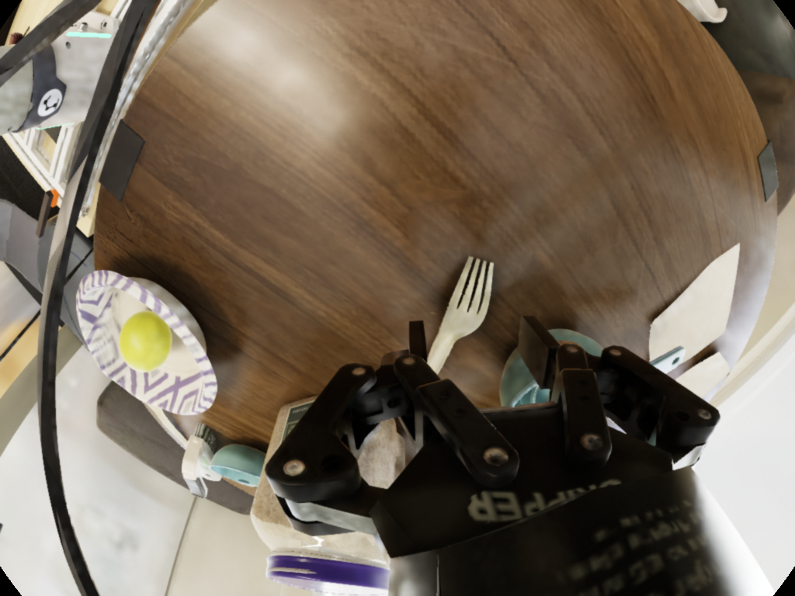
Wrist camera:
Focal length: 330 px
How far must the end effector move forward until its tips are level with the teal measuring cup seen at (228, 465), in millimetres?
48
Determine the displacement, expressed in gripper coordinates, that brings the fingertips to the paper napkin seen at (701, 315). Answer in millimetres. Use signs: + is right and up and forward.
258, -17, 60
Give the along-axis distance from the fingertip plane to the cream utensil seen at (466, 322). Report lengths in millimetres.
39
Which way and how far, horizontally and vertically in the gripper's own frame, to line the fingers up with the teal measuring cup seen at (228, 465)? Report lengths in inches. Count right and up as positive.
-8.3, -7.1
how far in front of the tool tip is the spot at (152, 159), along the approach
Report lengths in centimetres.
2.2
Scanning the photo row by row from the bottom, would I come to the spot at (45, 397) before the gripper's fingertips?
yep
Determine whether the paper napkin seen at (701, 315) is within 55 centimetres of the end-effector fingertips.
yep
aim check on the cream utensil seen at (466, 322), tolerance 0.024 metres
yep
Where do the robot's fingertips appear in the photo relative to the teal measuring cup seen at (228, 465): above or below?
above
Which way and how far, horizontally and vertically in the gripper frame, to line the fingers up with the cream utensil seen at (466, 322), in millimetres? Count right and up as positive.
5, -10
